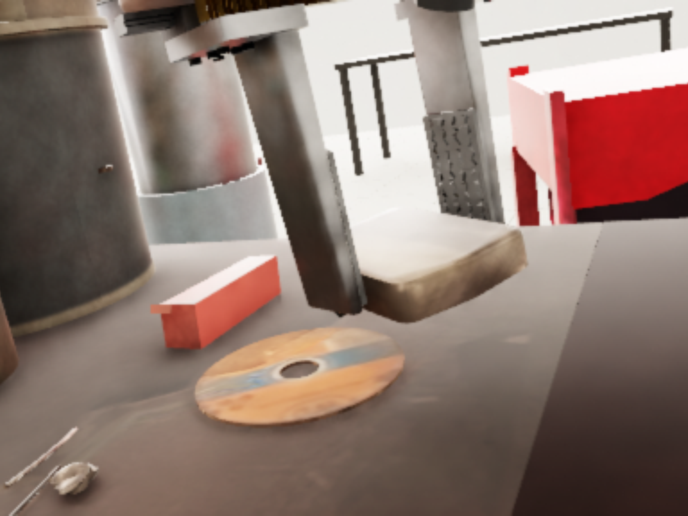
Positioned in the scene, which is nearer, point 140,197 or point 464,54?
point 464,54

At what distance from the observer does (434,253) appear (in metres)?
0.233

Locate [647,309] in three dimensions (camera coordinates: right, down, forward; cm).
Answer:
(13.4, 2.3, 32.4)

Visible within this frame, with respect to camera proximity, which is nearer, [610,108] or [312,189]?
[312,189]

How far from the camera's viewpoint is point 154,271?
0.516 metres

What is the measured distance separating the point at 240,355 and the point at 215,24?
0.188 meters

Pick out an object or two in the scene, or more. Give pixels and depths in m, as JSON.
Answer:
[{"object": "small block", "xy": [425, 282], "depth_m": 0.218}, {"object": "pebble", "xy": [70, 473], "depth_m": 0.253}, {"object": "red block", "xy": [235, 292], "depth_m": 0.387}]

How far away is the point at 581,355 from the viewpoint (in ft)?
0.957

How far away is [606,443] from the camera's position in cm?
23.1

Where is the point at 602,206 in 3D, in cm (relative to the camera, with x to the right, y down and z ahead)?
(24.0, -4.7, 68.0)

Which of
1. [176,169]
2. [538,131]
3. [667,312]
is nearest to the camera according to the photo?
[667,312]

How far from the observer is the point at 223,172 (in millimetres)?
901

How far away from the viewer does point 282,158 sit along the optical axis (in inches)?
8.74

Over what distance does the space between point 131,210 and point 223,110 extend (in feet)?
1.434

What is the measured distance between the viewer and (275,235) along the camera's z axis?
3.198 feet

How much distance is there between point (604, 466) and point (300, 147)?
13.2 centimetres

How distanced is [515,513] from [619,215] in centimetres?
52.9

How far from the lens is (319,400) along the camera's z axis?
286 millimetres
